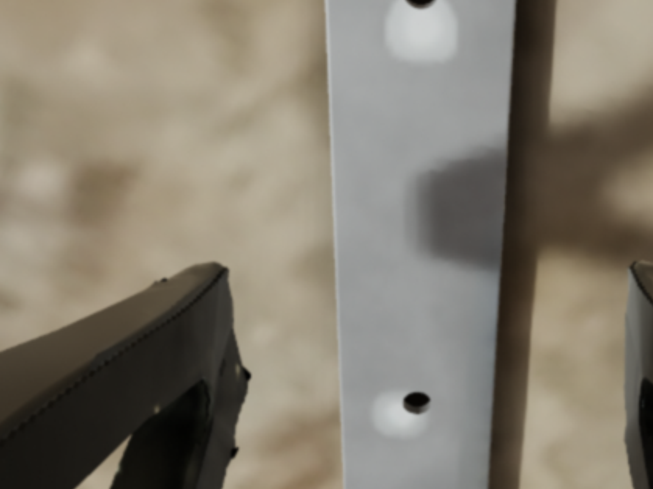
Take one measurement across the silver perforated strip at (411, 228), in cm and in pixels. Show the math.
Real size ≈ 2.2 cm
Edge pixels: (333, 228), (502, 228)
Size in pixels = 502 - 333 = 169 px
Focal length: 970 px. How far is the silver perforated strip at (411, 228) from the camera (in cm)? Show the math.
Depth = focal length * real size / size in pixels = 970 * 2.2 / 169 = 12.6 cm
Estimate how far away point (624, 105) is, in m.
0.126
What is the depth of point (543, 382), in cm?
14.8
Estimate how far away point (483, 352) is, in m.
0.139
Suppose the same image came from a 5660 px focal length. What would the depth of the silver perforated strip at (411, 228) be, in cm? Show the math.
Depth = focal length * real size / size in pixels = 5660 * 2.2 / 169 = 73.7 cm
